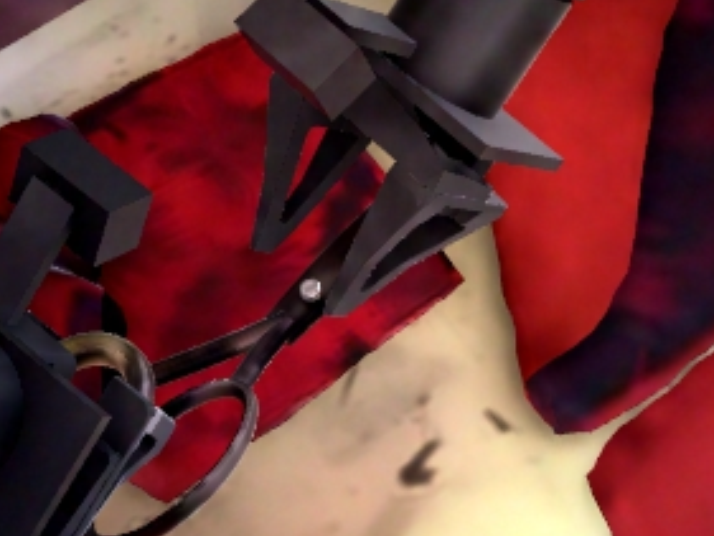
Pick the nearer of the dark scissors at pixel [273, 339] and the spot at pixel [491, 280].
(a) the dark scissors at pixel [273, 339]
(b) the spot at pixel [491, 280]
(a) the dark scissors at pixel [273, 339]

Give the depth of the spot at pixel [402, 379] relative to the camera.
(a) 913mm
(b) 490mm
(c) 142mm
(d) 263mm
(a) 913mm

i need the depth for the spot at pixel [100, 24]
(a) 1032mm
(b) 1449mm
(a) 1032mm

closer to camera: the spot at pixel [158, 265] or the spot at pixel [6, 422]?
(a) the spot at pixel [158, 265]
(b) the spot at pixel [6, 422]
(b) the spot at pixel [6, 422]

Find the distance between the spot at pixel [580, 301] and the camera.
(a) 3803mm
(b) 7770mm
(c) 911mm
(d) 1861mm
(c) 911mm

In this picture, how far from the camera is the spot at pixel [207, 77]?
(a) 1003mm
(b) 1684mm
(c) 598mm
(a) 1003mm

